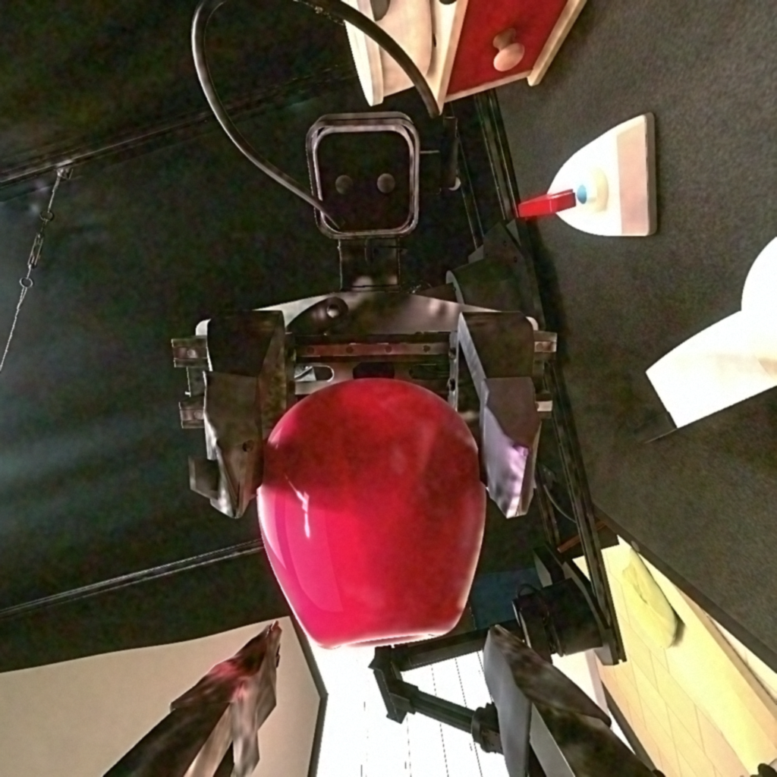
Relative distance to fingertips: is the spot at pixel (325, 200) or the spot at pixel (683, 162) closer?

The spot at pixel (325, 200) is closer.

If the end effector should aim straight at the toy iron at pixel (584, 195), what in-plane move is needed (cm)?

The offset is 15.5 centimeters right and 18.9 centimeters up.

Which way and how far, horizontally and vertically, to line the fingers up with the spot at pixel (675, 157) (cm)?

Roughly 19.1 centimeters right and 19.7 centimeters up.

Estimate how far from the lens the spot at pixel (675, 157) is. In cm, please.

Approximately 26.3 centimeters.

Give the along-axis distance from the fingertip plane to the toy iron. In cm, please.

About 23.3 centimeters.

